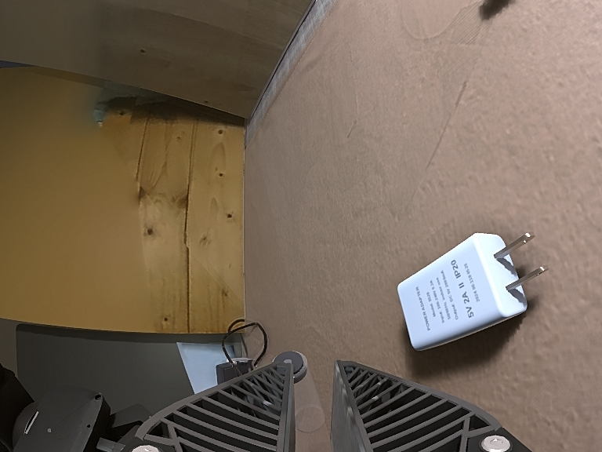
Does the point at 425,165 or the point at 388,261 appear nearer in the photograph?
the point at 425,165

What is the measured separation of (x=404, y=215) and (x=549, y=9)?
13.2 cm

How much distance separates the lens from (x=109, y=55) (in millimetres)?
387

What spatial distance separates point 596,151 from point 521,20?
69 mm

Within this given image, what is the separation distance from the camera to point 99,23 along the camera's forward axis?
1.061 feet

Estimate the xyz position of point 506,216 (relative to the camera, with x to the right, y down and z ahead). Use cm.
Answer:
(8.4, -0.4, 10.5)

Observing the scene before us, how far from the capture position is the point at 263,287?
1.287ft

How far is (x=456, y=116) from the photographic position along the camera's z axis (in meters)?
0.130

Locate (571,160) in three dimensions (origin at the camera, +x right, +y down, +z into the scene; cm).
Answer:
(9.7, -2.4, 7.8)

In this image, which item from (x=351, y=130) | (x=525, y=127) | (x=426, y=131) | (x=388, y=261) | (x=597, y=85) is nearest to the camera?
(x=597, y=85)

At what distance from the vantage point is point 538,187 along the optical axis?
92 mm

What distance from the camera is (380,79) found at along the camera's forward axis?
0.188 m

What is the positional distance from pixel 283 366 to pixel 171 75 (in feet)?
1.681

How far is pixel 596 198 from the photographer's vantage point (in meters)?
0.069

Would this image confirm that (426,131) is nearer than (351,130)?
Yes

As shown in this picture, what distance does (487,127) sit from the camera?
11.4 cm

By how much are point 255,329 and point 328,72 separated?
13.46 inches

